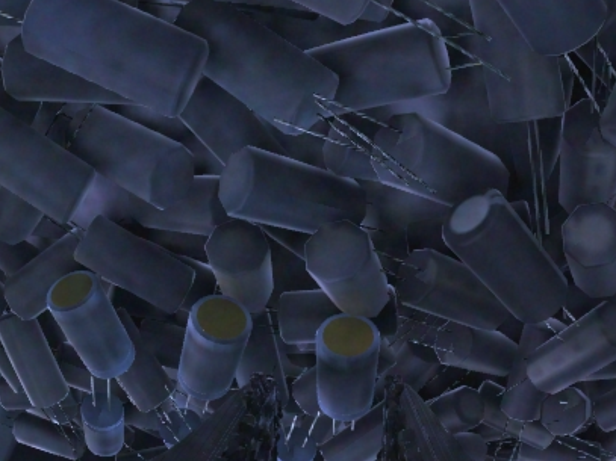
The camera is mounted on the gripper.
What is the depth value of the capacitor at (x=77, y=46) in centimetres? 6.1 centimetres
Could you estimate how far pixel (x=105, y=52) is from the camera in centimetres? 6.1 centimetres
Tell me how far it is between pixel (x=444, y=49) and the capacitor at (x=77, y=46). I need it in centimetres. 5.7 centimetres
